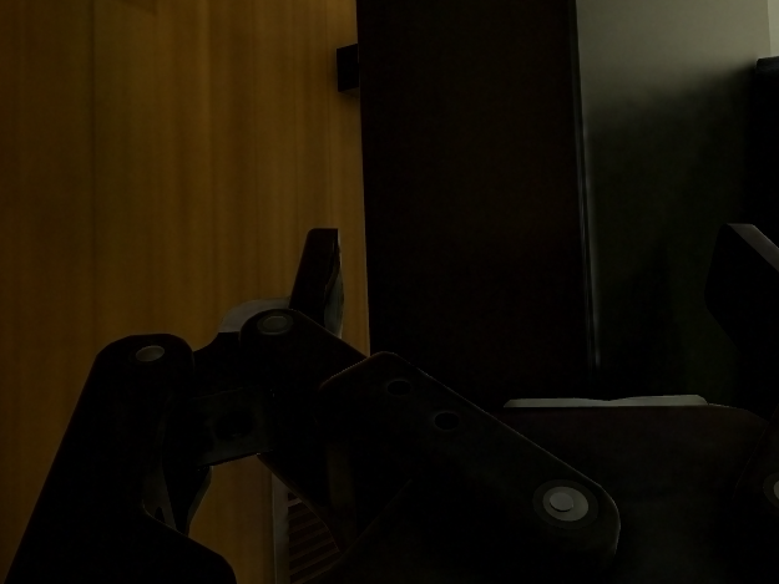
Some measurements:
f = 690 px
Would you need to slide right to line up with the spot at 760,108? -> yep
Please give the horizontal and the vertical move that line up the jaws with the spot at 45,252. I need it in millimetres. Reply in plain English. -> Needs 280 mm left and 146 mm down to point at the spot at 45,252.
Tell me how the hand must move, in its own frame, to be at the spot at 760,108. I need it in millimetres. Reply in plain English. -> The hand-frame displacement from the fingertips to the spot at 760,108 is 184 mm right, 34 mm down and 236 mm forward.
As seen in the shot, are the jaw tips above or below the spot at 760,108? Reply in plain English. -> In the shot, the jaw tips are below the spot at 760,108.
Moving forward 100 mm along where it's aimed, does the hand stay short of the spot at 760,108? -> yep
